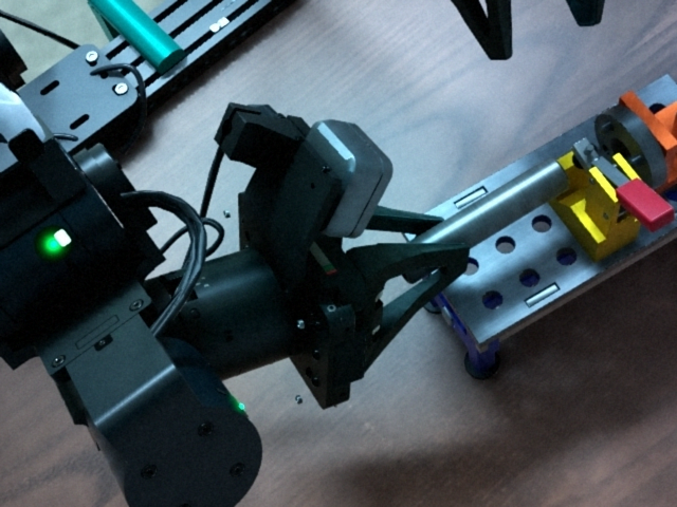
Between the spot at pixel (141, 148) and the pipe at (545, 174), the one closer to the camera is the pipe at (545, 174).
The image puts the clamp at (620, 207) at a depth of 20.8 inches.
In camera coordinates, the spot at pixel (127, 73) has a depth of 30.2 inches.
